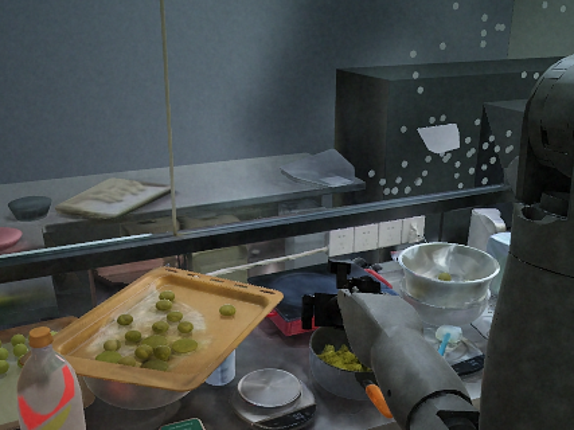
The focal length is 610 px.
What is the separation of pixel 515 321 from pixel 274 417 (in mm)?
770

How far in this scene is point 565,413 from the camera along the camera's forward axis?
0.57 meters

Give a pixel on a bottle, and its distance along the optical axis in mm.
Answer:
[58, 395], 1018 mm

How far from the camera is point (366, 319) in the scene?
96.1 cm

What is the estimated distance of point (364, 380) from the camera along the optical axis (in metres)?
1.28

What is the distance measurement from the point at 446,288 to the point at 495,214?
0.48 m

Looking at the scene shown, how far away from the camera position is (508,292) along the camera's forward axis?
59.4cm

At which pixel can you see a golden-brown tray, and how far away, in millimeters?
(137, 296), 1430 millimeters

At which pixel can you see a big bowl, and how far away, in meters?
[484,268], 1.667 meters

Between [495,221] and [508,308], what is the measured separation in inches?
52.40

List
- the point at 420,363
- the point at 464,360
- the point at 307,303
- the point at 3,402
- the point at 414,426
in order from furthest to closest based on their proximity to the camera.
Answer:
1. the point at 464,360
2. the point at 3,402
3. the point at 307,303
4. the point at 420,363
5. the point at 414,426

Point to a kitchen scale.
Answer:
(289, 398)

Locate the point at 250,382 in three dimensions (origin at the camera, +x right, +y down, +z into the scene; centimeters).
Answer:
(-7.9, 36.5, 132.9)

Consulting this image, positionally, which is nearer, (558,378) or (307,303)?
(558,378)

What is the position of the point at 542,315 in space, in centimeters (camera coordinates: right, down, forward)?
(23.1, 9.1, 56.2)

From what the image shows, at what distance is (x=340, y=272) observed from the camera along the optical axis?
1.21 metres

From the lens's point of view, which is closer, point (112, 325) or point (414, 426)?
point (414, 426)

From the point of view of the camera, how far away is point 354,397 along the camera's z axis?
4.309ft

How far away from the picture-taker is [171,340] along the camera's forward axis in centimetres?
128.1

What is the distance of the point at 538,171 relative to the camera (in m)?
0.62

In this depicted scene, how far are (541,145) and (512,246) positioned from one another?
0.10 meters
